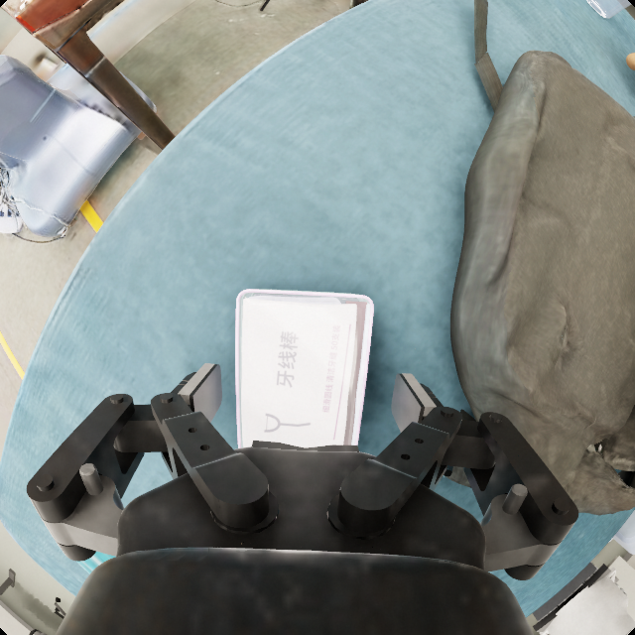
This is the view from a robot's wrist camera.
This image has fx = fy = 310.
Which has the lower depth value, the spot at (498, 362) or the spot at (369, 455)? the spot at (369, 455)
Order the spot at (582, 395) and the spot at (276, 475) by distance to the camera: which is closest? the spot at (276, 475)
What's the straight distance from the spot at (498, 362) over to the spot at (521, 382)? 0.017 metres
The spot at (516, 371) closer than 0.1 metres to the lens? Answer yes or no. no
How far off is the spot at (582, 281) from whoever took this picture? 0.144 metres
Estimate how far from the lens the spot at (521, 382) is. 0.127 metres
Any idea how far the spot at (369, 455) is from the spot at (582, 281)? 0.180 metres
